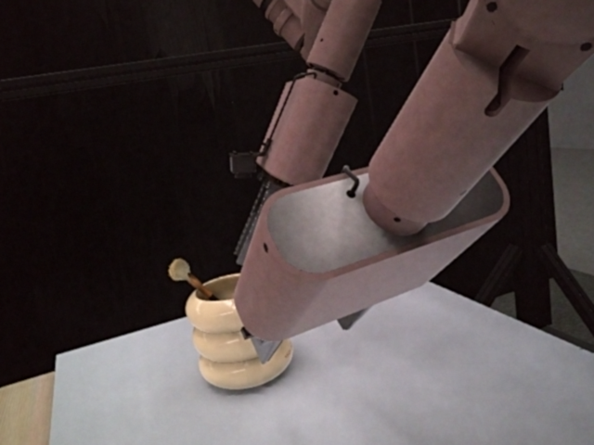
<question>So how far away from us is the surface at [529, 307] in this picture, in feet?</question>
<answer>5.9</answer>
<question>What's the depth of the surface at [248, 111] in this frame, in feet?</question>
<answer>5.4</answer>
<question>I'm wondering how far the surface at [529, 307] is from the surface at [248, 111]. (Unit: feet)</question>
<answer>3.6</answer>
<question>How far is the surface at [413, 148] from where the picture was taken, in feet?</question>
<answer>0.8</answer>
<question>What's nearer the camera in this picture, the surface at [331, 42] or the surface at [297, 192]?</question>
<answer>surface at [297, 192]</answer>
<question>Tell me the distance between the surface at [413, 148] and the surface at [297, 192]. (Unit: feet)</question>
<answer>0.2</answer>
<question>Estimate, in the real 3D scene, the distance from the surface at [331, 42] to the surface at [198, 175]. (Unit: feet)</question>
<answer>3.5</answer>
